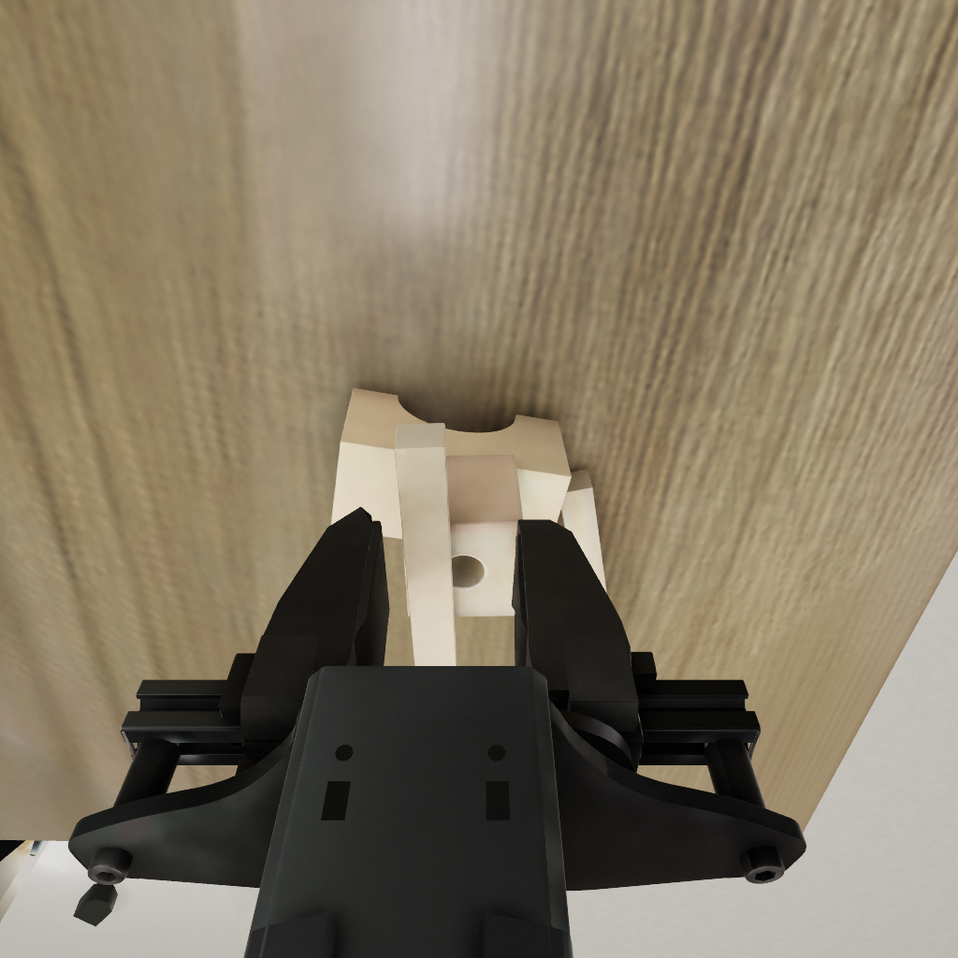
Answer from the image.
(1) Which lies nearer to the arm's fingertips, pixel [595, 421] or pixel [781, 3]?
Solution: The nearer one: pixel [595, 421].
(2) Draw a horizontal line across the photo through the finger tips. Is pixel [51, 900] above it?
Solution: No.
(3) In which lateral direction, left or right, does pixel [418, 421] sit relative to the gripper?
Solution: That's left.
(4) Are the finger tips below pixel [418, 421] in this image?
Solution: Yes.
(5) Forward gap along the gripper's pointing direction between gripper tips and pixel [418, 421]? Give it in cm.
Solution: Something like 6.0 cm.
